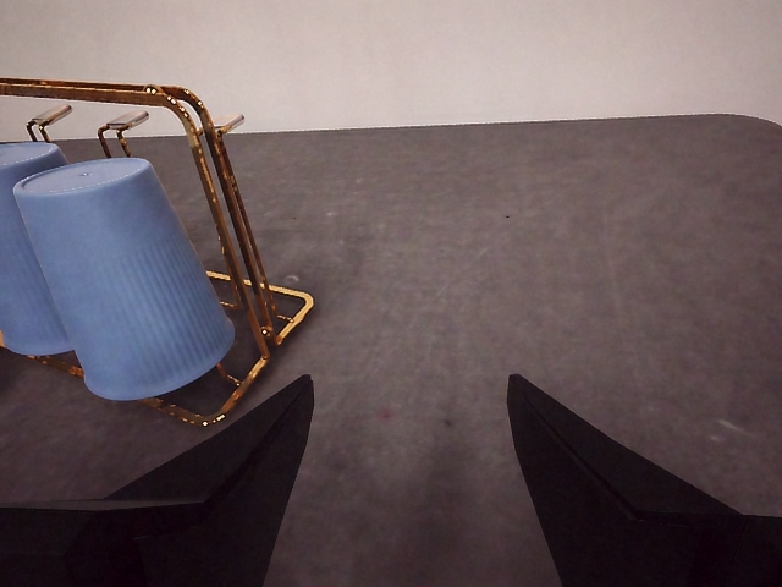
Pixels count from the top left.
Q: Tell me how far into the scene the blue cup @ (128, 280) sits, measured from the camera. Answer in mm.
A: Approximately 200 millimeters.
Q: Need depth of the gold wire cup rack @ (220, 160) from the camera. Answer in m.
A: 0.222 meters from the camera.
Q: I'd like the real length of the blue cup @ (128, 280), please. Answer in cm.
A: Best guess, 12.3 centimeters.
